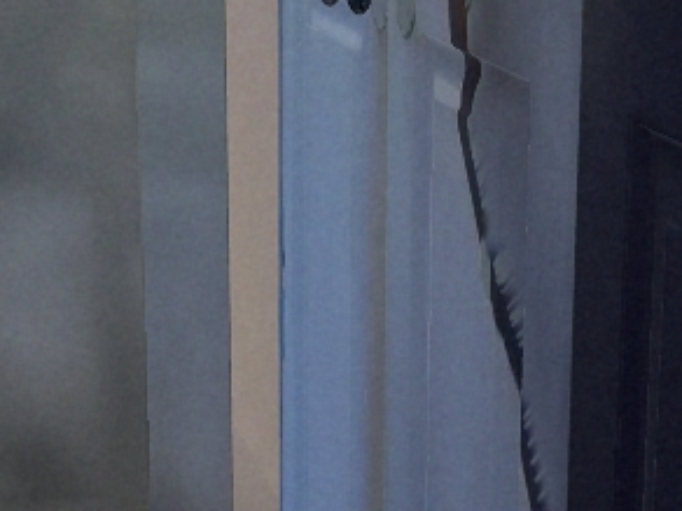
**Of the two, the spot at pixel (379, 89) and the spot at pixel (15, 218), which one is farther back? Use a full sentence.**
Between the spot at pixel (15, 218) and the spot at pixel (379, 89), the one that lies farther from the camera is the spot at pixel (15, 218).

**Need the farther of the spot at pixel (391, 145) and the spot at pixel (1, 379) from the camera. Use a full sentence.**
Comparing the spot at pixel (1, 379) and the spot at pixel (391, 145), the more distant object is the spot at pixel (1, 379).

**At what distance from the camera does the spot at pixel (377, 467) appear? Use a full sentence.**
Looking through the camera, the spot at pixel (377, 467) is about 1.22 m away.

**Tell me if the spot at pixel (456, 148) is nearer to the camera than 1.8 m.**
Yes.

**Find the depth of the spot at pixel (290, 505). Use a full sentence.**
Looking through the camera, the spot at pixel (290, 505) is about 1.48 m away.

